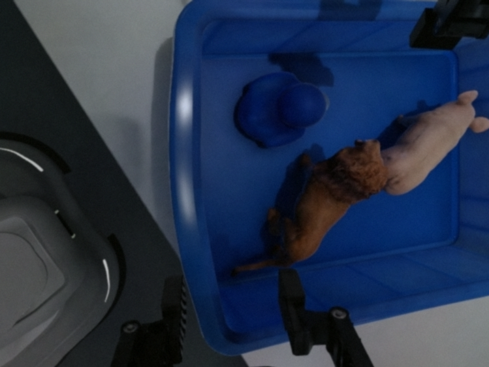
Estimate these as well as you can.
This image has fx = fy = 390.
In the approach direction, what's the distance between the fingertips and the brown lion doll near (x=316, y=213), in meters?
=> That'd be 0.066 meters.
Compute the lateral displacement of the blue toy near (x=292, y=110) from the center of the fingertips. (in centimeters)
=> 4.0 centimeters to the right to line up with the blue toy near (x=292, y=110).
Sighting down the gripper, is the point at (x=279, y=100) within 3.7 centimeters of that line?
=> No
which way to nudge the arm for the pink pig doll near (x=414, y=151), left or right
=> It's right for the pink pig doll near (x=414, y=151).
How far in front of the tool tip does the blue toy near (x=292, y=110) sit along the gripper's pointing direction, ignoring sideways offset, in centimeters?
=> 9.1 centimeters forward.
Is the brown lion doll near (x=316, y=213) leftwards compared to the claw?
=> No
